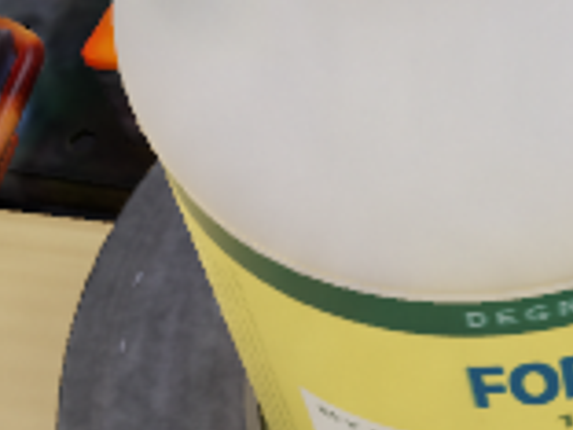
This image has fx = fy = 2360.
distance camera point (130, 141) 509 mm
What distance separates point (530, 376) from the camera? 209 mm
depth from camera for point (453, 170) 191 mm
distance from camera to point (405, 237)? 194 mm
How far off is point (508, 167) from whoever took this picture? 190 mm
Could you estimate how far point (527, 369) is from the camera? 208 mm
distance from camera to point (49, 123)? 518 mm
